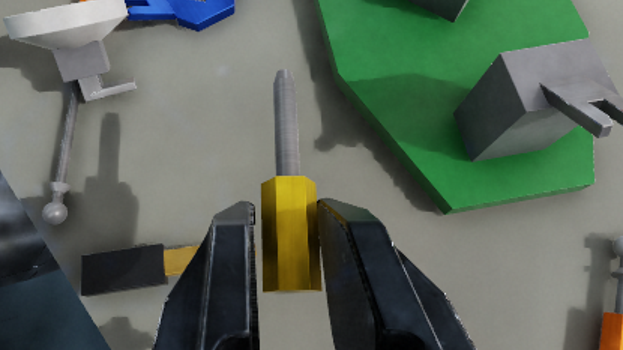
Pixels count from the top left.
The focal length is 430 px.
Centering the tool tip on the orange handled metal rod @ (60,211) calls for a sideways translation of 8.4 cm left.
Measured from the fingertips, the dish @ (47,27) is 11.3 cm away.
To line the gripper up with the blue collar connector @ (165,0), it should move 4.9 cm left and 3.6 cm up.
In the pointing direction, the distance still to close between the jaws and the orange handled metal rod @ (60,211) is 5.3 cm.
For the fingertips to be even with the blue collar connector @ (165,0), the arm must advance 12.9 cm.
